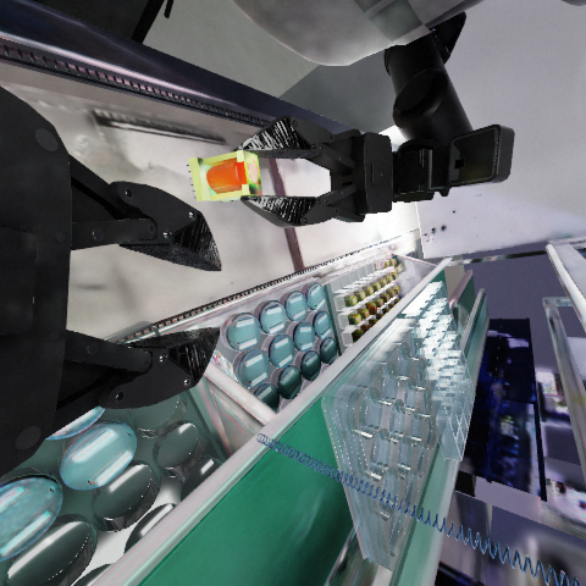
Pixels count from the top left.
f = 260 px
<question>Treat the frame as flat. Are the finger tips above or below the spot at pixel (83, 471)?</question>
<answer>The finger tips appear above the spot at pixel (83, 471) in the frame.</answer>
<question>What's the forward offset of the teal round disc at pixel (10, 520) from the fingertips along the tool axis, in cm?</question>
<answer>Something like 1.8 centimetres.</answer>
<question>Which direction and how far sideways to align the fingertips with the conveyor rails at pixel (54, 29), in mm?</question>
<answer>About 221 millimetres to the left, I think.</answer>
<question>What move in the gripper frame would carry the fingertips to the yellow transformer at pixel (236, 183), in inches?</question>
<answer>You'd move 0.4 inches to the right, 3.6 inches up and 0.3 inches forward.</answer>
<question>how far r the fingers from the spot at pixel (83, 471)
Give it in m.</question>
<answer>0.243 metres in a straight line.</answer>
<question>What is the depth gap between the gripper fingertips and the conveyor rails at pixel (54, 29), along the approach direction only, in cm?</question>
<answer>5.5 centimetres along the approach axis.</answer>
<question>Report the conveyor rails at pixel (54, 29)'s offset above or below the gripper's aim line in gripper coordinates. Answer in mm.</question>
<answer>The up/down offset of the conveyor rails at pixel (54, 29) from the tool axis, in gripper coordinates, is 299 millimetres up.</answer>
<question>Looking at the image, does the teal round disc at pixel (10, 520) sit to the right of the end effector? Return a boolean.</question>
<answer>False</answer>
